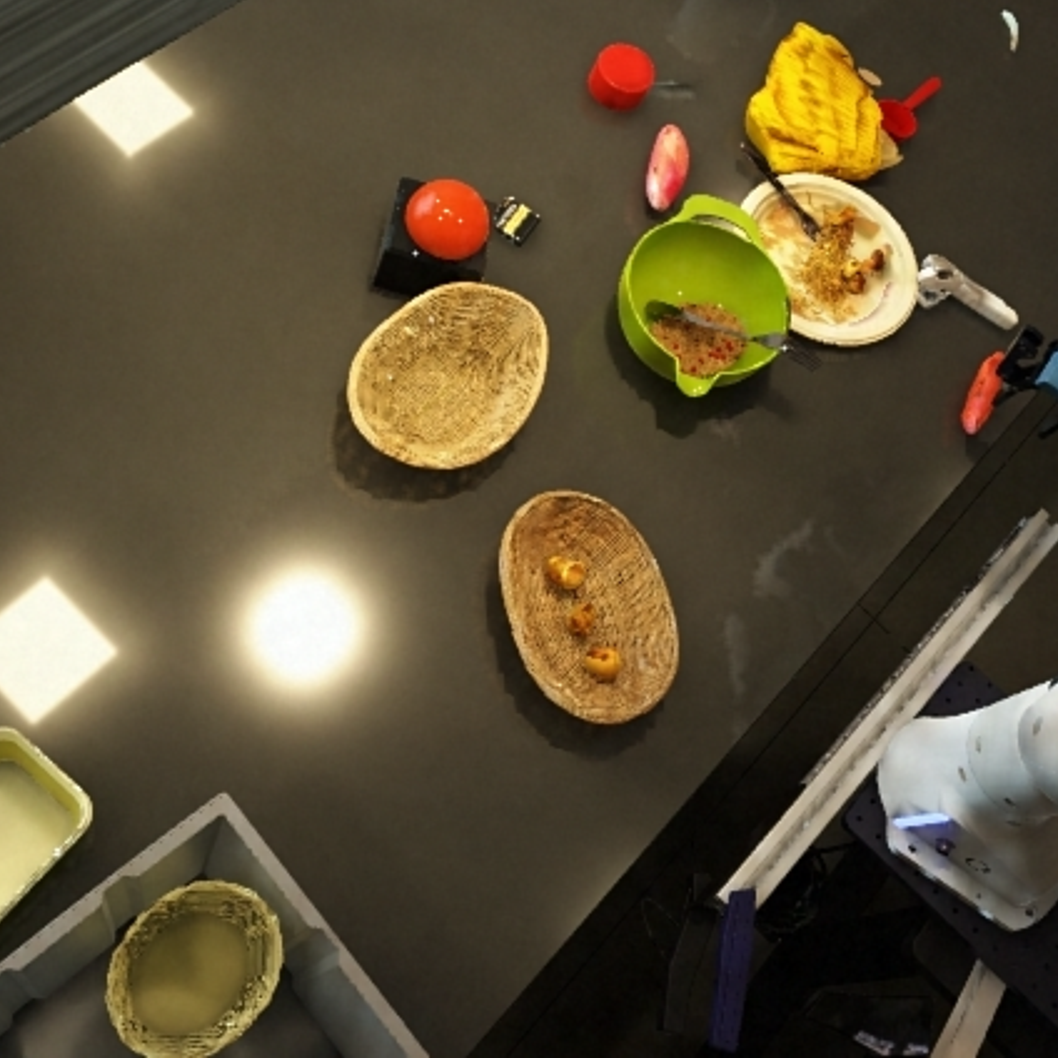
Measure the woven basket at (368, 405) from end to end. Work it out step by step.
Actual size ≈ 17.3 cm
Opposite edges: (372, 334), (528, 412)
Size in the image = √((528 - 372)² + (412 - 334)²) = 174 px
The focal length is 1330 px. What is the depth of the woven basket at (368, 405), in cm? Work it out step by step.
Depth = focal length · actual size / size in the image = 1330 · 17.3 / 174 = 132.2 cm
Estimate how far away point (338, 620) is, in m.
1.25
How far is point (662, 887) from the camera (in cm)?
214.5
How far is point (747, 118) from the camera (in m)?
1.58
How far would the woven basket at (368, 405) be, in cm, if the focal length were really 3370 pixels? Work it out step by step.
Depth = focal length · actual size / size in the image = 3370 · 17.3 / 174 = 335.1 cm
